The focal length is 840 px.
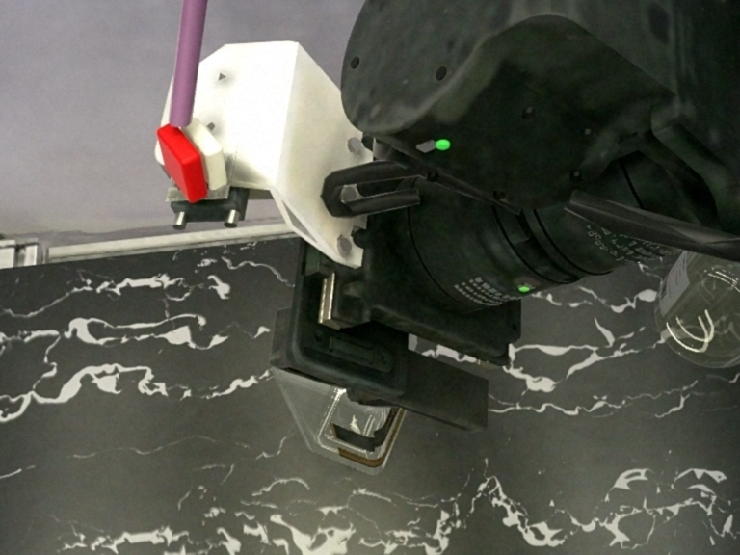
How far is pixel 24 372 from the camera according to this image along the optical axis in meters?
0.632

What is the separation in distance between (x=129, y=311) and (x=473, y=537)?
0.308 m

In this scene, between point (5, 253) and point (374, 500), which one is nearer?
point (374, 500)

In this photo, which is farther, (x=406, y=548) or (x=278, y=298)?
(x=278, y=298)

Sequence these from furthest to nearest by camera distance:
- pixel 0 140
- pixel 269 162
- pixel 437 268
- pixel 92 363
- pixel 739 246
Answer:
pixel 92 363 → pixel 0 140 → pixel 437 268 → pixel 269 162 → pixel 739 246

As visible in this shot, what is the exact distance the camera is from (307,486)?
59.6 cm

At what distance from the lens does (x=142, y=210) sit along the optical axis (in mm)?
673

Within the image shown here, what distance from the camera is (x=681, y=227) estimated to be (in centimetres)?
20.3

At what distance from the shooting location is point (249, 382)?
62.6cm

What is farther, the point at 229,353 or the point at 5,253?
the point at 5,253

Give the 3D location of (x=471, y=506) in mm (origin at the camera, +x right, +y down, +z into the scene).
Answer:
(71, 161, 588)

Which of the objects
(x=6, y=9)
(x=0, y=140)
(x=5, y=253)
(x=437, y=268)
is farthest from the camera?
(x=5, y=253)

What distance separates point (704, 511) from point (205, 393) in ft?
1.201

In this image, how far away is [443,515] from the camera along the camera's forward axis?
58.6 cm

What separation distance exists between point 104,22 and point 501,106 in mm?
328

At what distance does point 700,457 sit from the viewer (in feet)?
1.965

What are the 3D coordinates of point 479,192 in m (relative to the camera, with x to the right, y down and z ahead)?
(0.033, -0.026, 0.254)

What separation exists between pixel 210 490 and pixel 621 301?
340 mm

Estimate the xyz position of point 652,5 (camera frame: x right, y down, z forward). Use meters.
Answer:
(0.067, -0.064, 0.197)

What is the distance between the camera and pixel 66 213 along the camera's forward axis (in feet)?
2.235

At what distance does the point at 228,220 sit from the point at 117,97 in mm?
303

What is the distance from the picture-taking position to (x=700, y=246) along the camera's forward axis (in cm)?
20.1

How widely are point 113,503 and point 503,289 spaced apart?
0.415 metres
